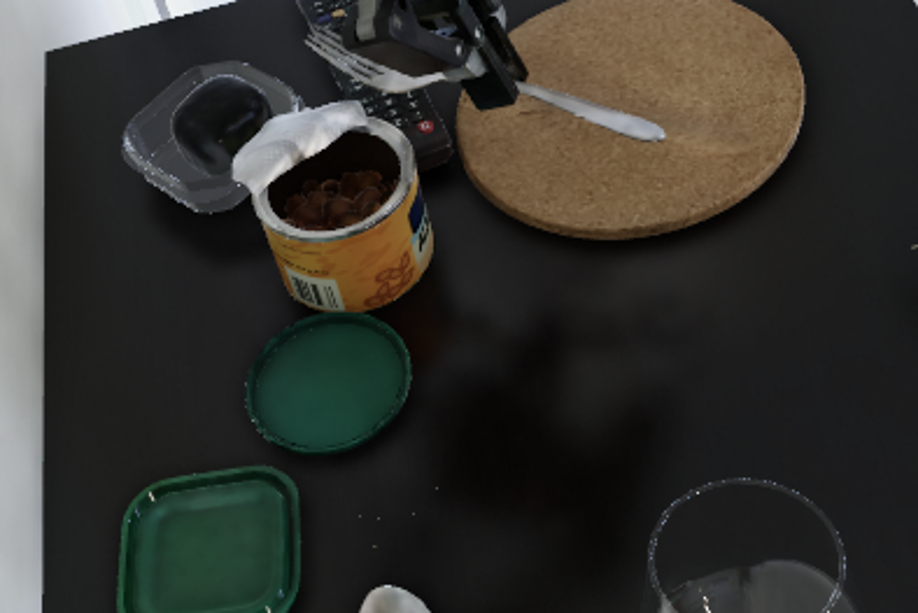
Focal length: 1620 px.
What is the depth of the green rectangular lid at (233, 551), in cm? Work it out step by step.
Actual span ≈ 9.0 cm
Endpoints: (119, 564), (300, 544)
Apparent span = √((300 − 119)² + (564 − 544)²) = 182 px
Distance = focal length × actual span ÷ apparent span = 1620 × 9.0 ÷ 182 = 80.1 cm
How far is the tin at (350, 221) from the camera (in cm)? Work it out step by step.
Actual span ≈ 11.1 cm
Endpoints: (298, 112), (390, 305)
Apparent span = √((390 − 298)² + (305 − 112)²) = 214 px
Distance = focal length × actual span ÷ apparent span = 1620 × 11.1 ÷ 214 = 84.0 cm
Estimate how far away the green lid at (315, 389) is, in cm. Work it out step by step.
Actual span ≈ 8.7 cm
Endpoints: (251, 421), (405, 345)
Apparent span = √((405 − 251)² + (421 − 345)²) = 172 px
Distance = focal length × actual span ÷ apparent span = 1620 × 8.7 ÷ 172 = 81.9 cm
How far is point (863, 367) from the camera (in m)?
0.748
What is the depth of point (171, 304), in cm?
88.6
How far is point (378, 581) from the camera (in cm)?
74.8
